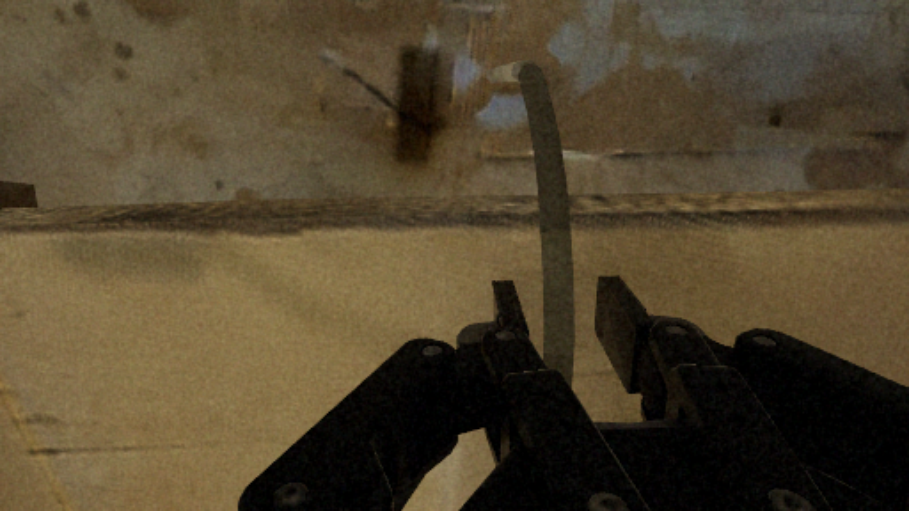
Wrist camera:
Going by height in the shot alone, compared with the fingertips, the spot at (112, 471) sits lower.
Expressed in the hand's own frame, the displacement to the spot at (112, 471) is 18 cm to the left, 8 cm down and 1 cm forward.
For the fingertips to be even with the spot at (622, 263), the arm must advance 1 cm.
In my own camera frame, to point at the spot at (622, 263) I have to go up.
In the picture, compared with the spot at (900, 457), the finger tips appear higher.
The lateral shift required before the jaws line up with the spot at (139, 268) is 15 cm to the left.
